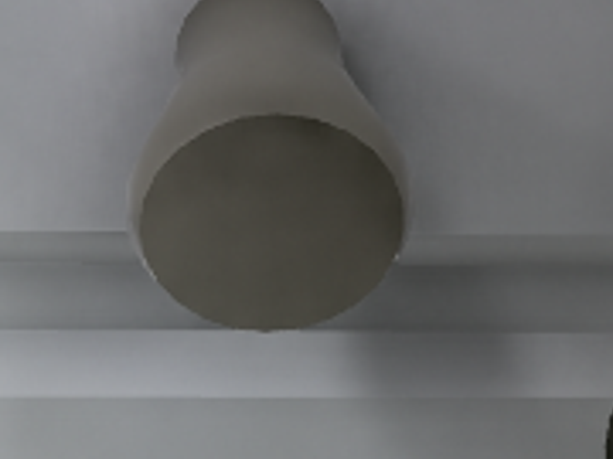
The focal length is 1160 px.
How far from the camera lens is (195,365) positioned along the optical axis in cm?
11.1

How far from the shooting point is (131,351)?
11.1 centimetres

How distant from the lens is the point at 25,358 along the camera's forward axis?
0.360ft

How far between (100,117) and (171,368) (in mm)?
29

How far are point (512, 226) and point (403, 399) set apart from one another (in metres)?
0.021

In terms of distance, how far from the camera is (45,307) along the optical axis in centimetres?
10.9

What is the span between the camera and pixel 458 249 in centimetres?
10.6

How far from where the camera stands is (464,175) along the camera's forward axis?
9.8 centimetres

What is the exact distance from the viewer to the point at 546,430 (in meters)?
0.116

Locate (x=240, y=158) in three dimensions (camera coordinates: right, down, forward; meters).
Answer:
(-0.004, -0.004, 0.067)

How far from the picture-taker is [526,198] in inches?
3.95

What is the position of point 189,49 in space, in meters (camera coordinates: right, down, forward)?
(-0.008, -0.013, 0.083)

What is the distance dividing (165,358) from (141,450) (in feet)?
0.034

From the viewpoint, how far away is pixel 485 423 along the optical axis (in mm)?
115

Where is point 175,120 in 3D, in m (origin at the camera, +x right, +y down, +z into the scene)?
(-0.008, -0.006, 0.067)
